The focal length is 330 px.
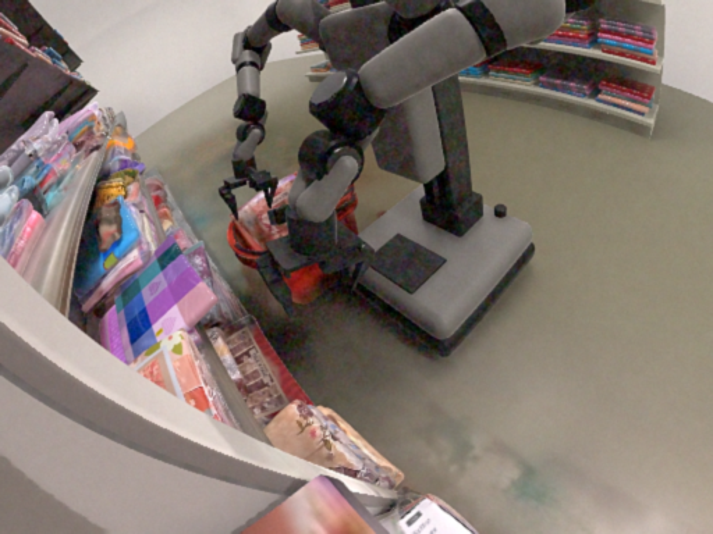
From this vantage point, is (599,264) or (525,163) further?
(525,163)

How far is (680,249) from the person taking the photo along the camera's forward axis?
0.829m

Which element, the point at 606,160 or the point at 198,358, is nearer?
the point at 198,358

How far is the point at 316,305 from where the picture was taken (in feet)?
3.918

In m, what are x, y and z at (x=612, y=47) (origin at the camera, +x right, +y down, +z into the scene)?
(1.369, -1.175, 1.117)

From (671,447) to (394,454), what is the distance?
0.778 meters

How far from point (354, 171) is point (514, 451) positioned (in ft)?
2.525

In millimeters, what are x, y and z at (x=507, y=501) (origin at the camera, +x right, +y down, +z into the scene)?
(361, 560, 594)

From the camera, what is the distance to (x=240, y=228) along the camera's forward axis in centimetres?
115.6

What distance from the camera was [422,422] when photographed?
0.806 meters

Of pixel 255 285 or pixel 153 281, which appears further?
pixel 255 285

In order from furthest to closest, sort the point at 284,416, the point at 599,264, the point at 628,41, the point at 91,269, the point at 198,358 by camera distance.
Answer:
the point at 628,41 > the point at 599,264 > the point at 91,269 > the point at 284,416 > the point at 198,358

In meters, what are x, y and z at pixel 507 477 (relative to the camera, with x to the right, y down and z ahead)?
(0.368, 0.514, 0.635)

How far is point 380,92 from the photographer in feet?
0.926

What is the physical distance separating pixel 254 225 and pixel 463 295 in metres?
0.737

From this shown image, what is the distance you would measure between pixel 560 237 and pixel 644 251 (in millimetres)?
349

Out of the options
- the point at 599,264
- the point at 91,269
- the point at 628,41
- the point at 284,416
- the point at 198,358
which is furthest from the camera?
the point at 628,41

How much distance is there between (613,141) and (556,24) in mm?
1739

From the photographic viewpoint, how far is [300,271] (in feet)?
3.551

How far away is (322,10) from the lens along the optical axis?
56.2 centimetres

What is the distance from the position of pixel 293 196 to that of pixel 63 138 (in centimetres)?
72.1

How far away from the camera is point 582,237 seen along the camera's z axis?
1029mm

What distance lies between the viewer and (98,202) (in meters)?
1.011
